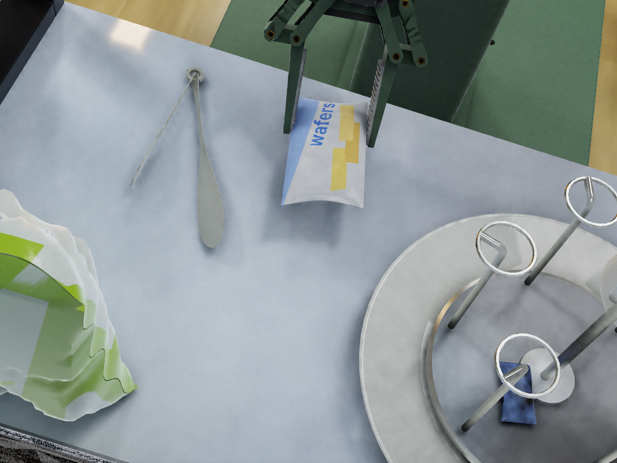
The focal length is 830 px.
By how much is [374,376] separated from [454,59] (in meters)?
0.537

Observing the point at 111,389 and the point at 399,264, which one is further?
the point at 399,264

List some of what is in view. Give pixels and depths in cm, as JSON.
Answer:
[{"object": "wafer snack packet", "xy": [331, 140], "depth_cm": 66.3}, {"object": "metal cup rack", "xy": [541, 312], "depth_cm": 63.2}]

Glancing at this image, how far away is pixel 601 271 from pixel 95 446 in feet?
1.336

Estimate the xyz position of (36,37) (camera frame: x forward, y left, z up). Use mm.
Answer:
(713, 230, 164)

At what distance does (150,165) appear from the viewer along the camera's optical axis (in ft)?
2.220

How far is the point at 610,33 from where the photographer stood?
1737 mm

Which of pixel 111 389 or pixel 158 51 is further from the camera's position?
pixel 158 51

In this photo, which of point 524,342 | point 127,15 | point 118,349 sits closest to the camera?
point 118,349

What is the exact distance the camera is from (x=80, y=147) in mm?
675

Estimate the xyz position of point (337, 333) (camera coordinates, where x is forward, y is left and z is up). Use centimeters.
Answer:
(62.6, -2.2, -7.6)

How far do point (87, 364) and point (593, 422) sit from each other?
35.6 cm

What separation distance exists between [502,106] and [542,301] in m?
0.578

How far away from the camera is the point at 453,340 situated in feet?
1.997

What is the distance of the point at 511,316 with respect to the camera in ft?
2.056

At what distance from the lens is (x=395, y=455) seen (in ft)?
1.827

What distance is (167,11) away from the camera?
62.07 inches

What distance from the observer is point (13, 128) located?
2.214 feet
